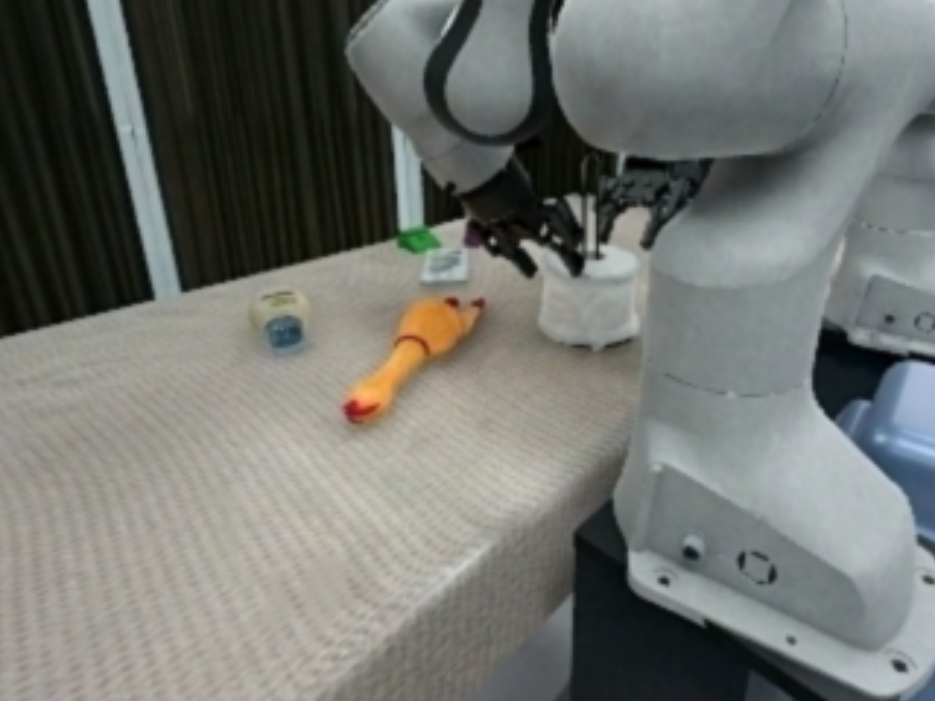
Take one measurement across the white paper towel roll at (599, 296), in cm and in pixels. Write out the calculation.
True size: about 11.5 cm
Opposite edges: (543, 296), (634, 296)
Size in the image = 634 - 543 = 91 px
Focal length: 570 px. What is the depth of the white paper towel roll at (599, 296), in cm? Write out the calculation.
Depth = focal length * true size / size in the image = 570 * 11.5 / 91 = 72.0 cm
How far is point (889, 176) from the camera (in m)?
0.688
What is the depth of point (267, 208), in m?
1.252
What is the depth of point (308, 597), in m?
0.384
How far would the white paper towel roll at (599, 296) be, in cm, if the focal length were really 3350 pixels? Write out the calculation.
Depth = focal length * true size / size in the image = 3350 * 11.5 / 91 = 423.4 cm
